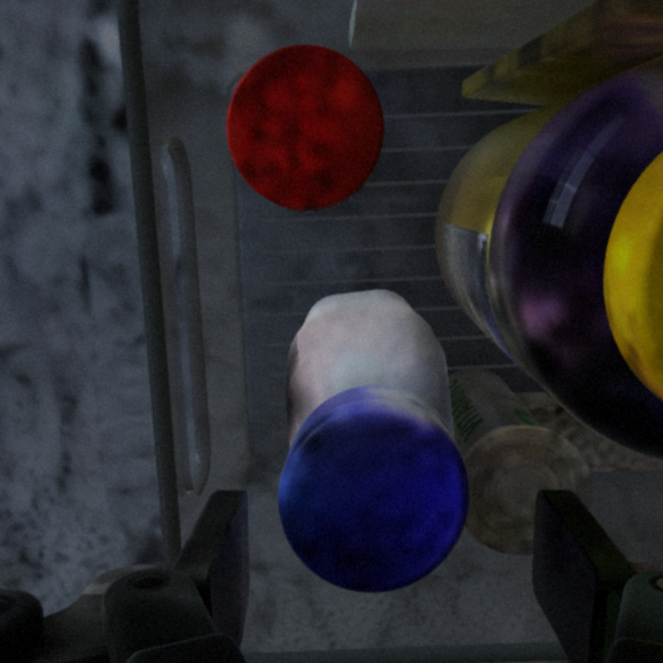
- How far does the camera sit from the surface at 590,439?
(A) 26.6 centimetres (B) 46.4 centimetres
- A
- The surface at 502,491 or the surface at 629,15: which one is farther away from the camera?
(A) the surface at 502,491 (B) the surface at 629,15
- A
- Tell me the distance from the viewpoint to the surface at 636,355.
(A) 24.3 centimetres (B) 95.4 centimetres (C) 12.3 centimetres (D) 48.2 centimetres
- C
- Between the surface at 629,15 and the surface at 590,439, how far is it?
(A) 56.6 centimetres (B) 17.8 centimetres (C) 31.8 centimetres
- B
- Is the distance from the camera to the surface at 492,411 smaller than the distance from the camera to the surface at 418,569?
(A) No (B) Yes
- A
- Range to the surface at 613,132?
(A) 28.2 centimetres (B) 13.3 centimetres (C) 6.2 centimetres (D) 2.9 centimetres
- B
